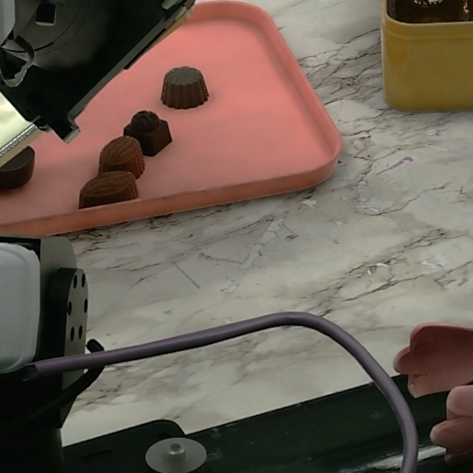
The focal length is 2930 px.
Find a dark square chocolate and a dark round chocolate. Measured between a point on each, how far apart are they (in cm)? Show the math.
Dark square chocolate: at (159, 135), depth ≈ 168.4 cm
Dark round chocolate: at (186, 91), depth ≈ 172.4 cm
Offset in the image plane ≈ 3.1 cm
Depth offset = 172.4 - 168.4 = 4.0 cm
Straight-line distance = sqrt(offset in the image plane^2 + depth offset^2) = sqrt(3.1^2 + 4.0^2) = 5.1 cm
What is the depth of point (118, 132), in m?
1.710
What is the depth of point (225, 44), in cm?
179.5
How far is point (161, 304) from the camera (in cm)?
155.5
